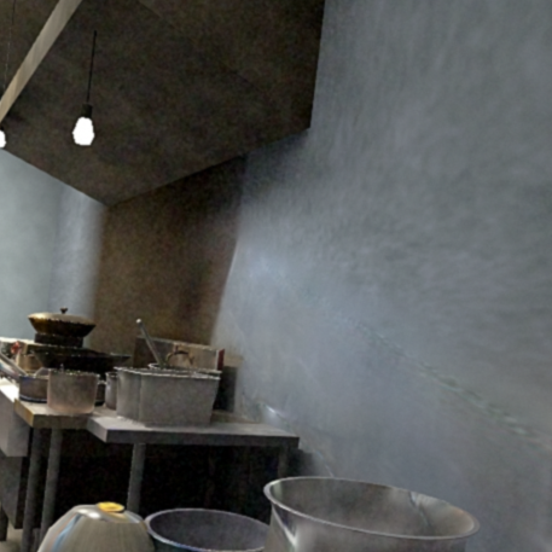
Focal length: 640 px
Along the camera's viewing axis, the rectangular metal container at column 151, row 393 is 1.87 m out.
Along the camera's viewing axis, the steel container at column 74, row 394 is 1.88 m out.
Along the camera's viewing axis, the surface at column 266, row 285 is 2.43 m out.
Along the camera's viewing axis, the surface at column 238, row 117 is 2.46 m out.
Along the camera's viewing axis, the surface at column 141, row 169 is 3.38 m out.
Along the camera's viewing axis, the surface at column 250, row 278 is 2.54 m out.
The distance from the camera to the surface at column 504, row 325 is 1.51 m.
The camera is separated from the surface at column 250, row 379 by 2.42 m.
